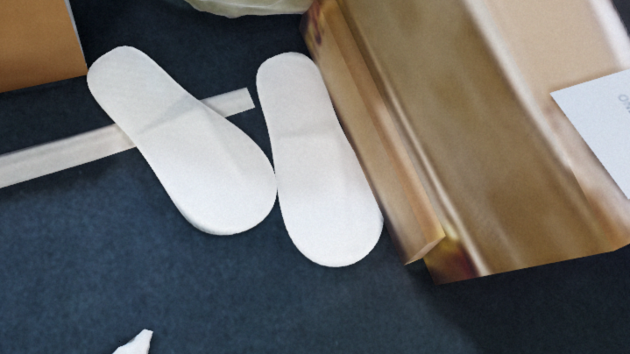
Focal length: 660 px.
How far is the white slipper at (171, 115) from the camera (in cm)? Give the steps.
Actual span: about 27.7 cm
Opposite edges: (119, 46), (254, 225)
Span in pixels = sqrt((254 - 119)^2 + (225 - 46)^2) = 224 px
Distance = focal length * actual span / span in pixels = 660 * 27.7 / 224 = 81.6 cm
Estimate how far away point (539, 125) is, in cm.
49.2
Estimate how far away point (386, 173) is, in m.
0.72
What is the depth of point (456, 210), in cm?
65.3
